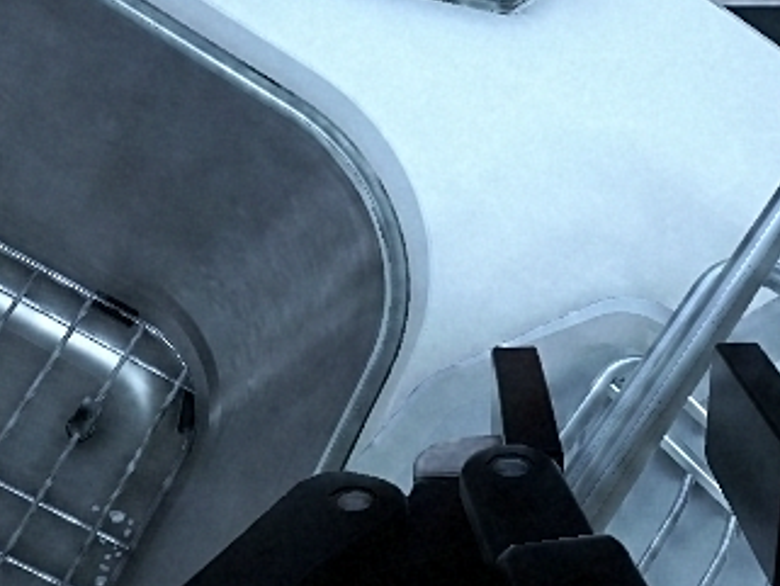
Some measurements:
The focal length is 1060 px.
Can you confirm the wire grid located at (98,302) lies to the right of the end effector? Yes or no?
no
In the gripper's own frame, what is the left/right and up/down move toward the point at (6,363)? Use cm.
23.5 centimeters left / 13.0 centimeters down
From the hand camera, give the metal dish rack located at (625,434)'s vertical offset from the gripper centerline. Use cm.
1.7 centimeters down
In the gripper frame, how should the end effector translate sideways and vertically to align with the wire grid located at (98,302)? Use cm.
19.2 centimeters left / 10.5 centimeters down
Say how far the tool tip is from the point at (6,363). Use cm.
approximately 42.0 centimeters
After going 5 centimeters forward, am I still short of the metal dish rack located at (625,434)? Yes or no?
no
